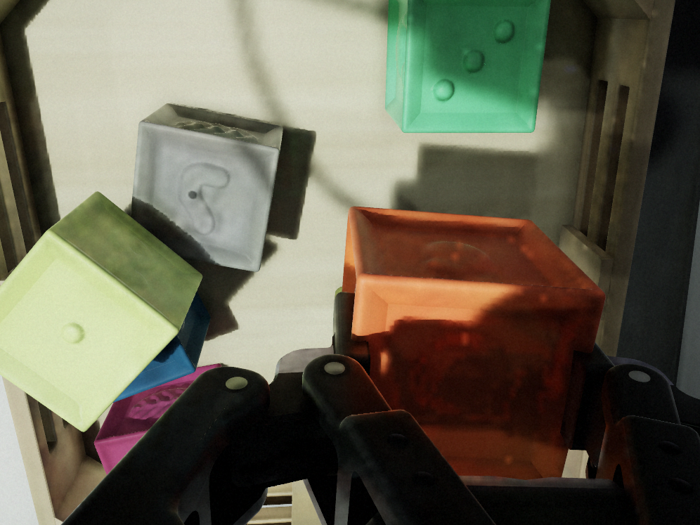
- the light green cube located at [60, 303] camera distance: 21cm.
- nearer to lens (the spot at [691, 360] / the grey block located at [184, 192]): The grey block located at [184, 192].
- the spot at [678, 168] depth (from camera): 111cm.
